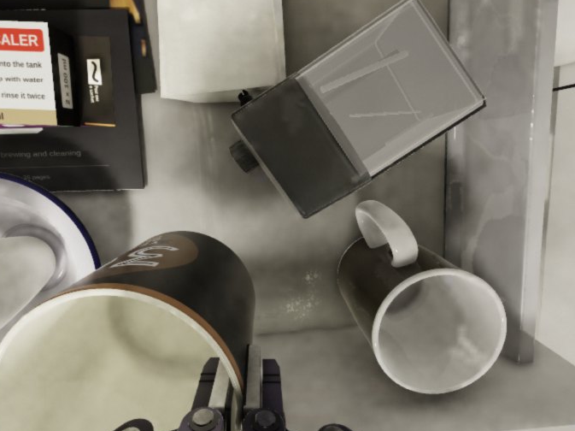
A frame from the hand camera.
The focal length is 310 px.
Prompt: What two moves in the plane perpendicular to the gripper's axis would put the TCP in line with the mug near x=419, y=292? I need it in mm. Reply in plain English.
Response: Shift 157 millimeters right and 35 millimeters down.

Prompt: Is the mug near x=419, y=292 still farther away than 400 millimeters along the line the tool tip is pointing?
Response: No

